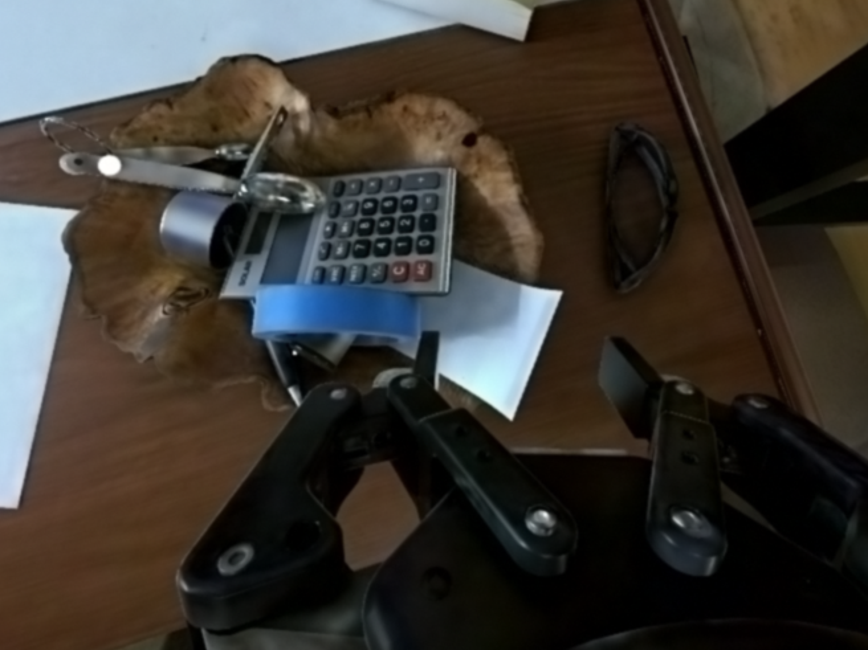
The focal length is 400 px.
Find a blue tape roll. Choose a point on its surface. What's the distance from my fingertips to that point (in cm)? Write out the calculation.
Where the fingertips would meet: pixel (521, 349), depth ≈ 17.0 cm
Blue tape roll: pixel (285, 319), depth ≈ 20.5 cm
Ahead = object depth - fingertip depth = 20.5 - 17.0 = 3.5 cm
Right of the fingertips ≈ -11.4 cm
Down from the fingertips ≈ -0.9 cm
Total distance = sqrt(ahead^2 + right^2 + down^2) = sqrt(3.5^2 + (-11.4)^2 + (-0.9)^2) = 12.0 cm
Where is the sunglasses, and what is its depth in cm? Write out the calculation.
Location: (628, 131)
Edges: (642, 127), (642, 280)
Size in the image = 280 - 127 = 153 px
True size ≈ 11.7 cm
Depth = focal length * true size / size in the image = 400 * 11.7 / 153 = 30.6 cm
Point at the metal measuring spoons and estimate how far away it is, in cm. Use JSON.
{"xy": [129, 168], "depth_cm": 24.6}
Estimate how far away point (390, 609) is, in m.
0.06
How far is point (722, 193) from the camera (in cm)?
33.1
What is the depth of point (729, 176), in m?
0.33
